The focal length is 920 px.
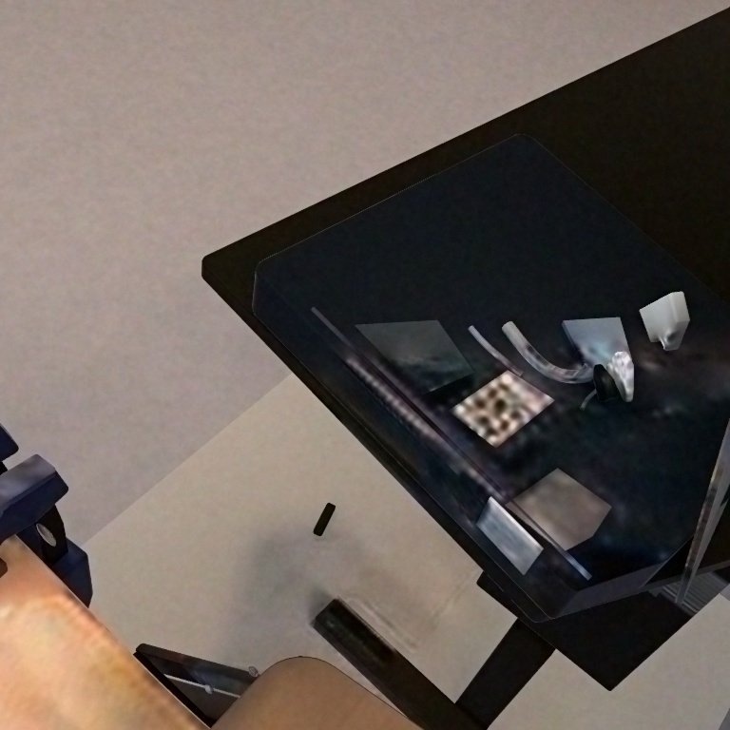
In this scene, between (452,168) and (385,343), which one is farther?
(452,168)

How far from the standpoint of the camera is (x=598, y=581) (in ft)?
1.765

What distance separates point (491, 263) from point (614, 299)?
0.313 ft

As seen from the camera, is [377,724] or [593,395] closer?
[377,724]

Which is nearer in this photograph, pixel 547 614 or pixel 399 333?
pixel 547 614

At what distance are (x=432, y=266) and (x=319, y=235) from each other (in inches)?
3.41

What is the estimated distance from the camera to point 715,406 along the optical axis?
636 mm

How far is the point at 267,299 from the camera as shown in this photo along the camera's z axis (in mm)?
650

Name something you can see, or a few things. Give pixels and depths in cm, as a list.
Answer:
- black case (499, 380): 61.8 cm

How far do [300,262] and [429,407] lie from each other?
0.481 ft

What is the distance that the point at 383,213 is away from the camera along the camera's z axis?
2.305 ft

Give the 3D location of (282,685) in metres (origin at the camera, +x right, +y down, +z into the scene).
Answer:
(-0.029, 0.114, 0.326)

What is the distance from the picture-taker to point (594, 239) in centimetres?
72.4

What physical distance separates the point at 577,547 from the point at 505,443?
8.0 cm

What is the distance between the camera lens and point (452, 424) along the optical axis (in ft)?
1.936

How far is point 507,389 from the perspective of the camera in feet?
2.018

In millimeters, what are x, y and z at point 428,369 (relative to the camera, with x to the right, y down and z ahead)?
(42, 3, 615)

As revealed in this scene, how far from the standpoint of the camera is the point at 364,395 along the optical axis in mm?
609
